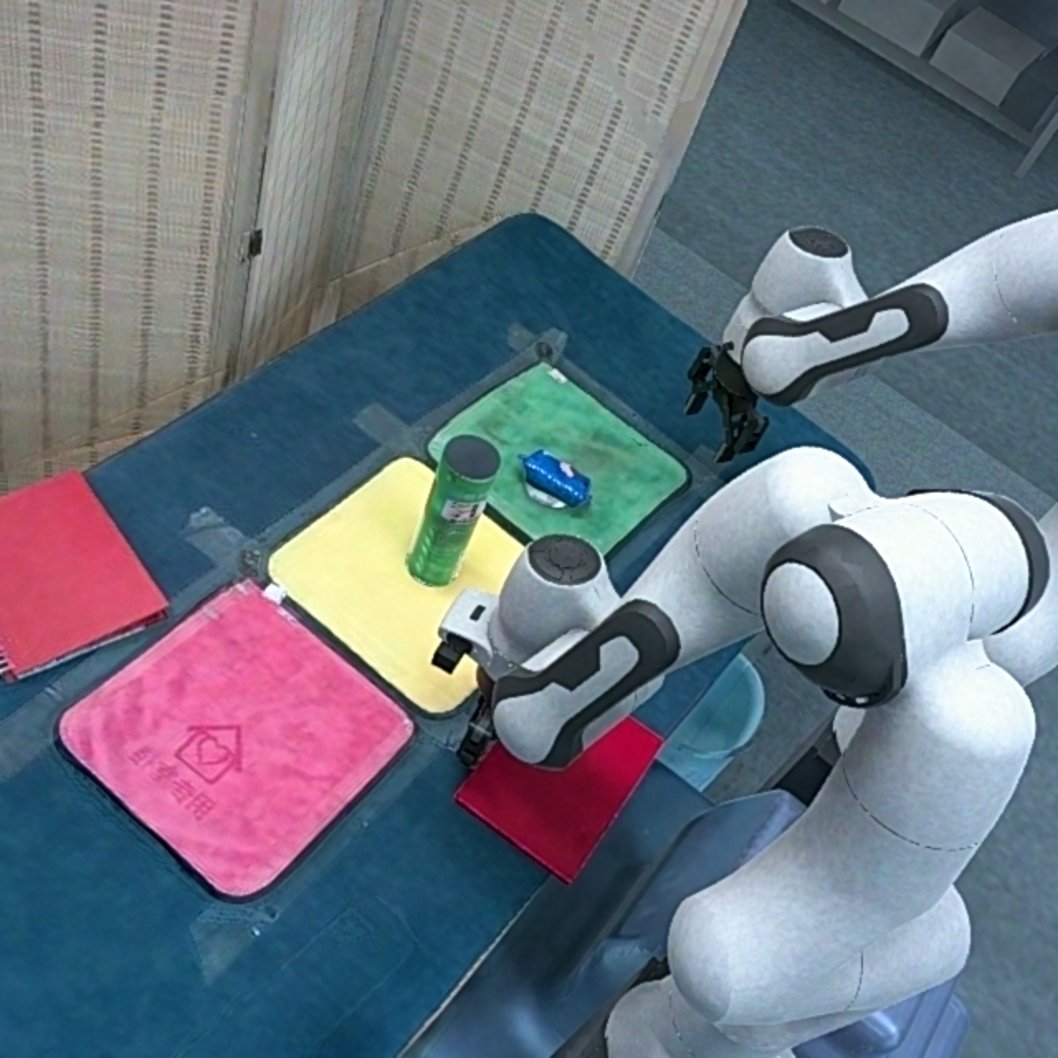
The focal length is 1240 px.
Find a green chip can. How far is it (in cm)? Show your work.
Position in the image: (475, 455)
Edge pixels: (426, 502), (479, 520)
Size in pixels = sqrt((479 - 426)**2 + (520 - 502)**2) = 56 px
Real size ~ 6.3 cm
Distance = focal length * real size / size in pixels = 1240 * 6.3 / 56 = 139.5 cm
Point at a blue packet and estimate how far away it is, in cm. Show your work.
Position in the image: (559, 485)
Edge pixels: (517, 456), (591, 500)
Size in pixels = sqrt((591 - 517)**2 + (500 - 456)**2) = 86 px
Real size ~ 11.8 cm
Distance = focal length * real size / size in pixels = 1240 * 11.8 / 86 = 170.1 cm
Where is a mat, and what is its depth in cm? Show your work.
Position in the image: (169, 716)
Edge pixels: (176, 592), (365, 763)
Size in pixels = sqrt((365 - 176)**2 + (763 - 592)**2) = 255 px
Real size ~ 29.5 cm
Distance = focal length * real size / size in pixels = 1240 * 29.5 / 255 = 143.5 cm
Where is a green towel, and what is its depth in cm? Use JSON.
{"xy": [567, 424], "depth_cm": 174.3}
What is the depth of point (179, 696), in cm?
133.6
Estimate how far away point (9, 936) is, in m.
1.151
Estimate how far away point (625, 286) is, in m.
1.966
